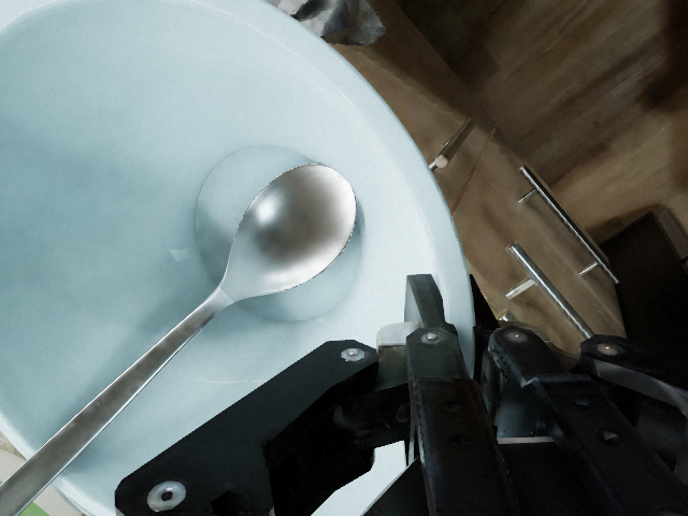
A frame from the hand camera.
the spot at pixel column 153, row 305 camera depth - 25.1 centimetres.
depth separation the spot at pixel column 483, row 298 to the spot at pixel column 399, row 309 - 6.0 centimetres.
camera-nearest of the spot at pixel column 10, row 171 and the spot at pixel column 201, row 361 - The spot at pixel column 10, row 171.
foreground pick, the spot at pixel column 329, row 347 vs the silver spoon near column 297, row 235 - The spot at pixel column 329, row 347.
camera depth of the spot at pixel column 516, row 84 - 103.8 centimetres.
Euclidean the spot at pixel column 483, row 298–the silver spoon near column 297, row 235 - 9.7 centimetres.
